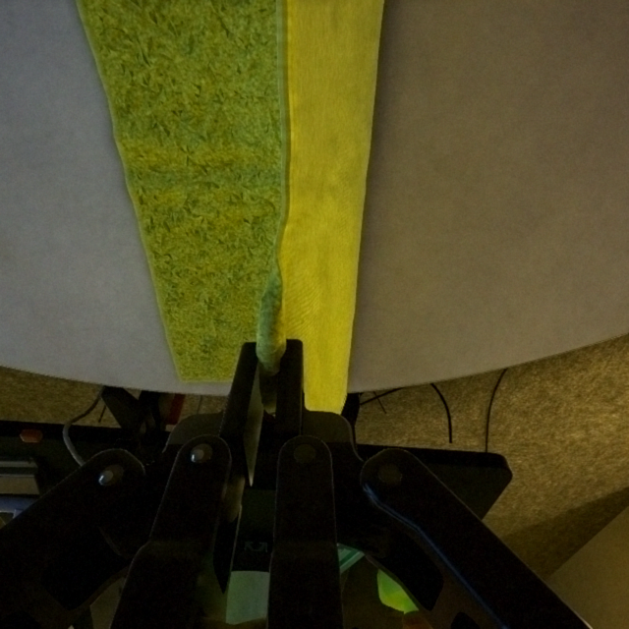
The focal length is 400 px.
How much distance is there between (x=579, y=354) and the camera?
1.34m

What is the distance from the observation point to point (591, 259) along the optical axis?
11.94 inches

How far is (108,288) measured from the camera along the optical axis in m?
0.32

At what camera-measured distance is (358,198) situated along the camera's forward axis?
0.754ft

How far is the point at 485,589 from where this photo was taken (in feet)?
0.22

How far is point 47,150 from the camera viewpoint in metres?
0.26

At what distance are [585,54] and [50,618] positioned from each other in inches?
12.80

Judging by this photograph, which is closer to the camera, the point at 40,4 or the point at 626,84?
the point at 40,4

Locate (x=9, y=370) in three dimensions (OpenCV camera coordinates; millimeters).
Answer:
(-1052, 191, 1378)

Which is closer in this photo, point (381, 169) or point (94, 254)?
point (381, 169)

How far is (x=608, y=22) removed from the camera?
21.6 centimetres

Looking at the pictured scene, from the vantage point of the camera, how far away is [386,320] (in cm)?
33.8

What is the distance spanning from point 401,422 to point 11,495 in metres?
1.30

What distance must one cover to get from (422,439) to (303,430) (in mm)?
1650

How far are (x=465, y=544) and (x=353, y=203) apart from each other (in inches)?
7.08

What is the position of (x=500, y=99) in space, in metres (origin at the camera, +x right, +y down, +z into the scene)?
(0.111, -0.128, 0.238)

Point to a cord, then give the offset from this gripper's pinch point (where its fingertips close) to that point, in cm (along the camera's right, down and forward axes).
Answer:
[70, 445], offset (-22.6, 11.3, 25.9)

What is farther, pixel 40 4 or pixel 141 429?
pixel 141 429
